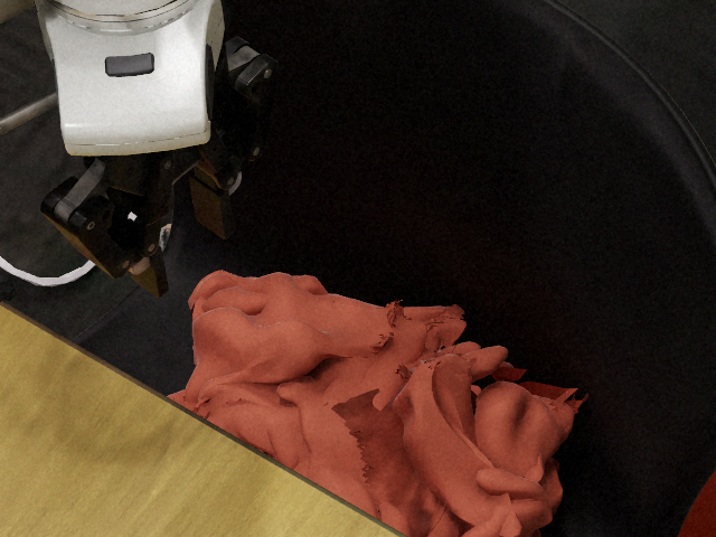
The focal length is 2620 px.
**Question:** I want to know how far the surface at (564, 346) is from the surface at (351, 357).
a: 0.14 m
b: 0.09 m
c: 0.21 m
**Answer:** a

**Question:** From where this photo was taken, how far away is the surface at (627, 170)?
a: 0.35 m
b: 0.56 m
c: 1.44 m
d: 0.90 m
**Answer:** c

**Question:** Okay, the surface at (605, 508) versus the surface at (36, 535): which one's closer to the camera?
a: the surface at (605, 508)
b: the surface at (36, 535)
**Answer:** b

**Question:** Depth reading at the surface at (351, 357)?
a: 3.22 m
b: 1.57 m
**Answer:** b

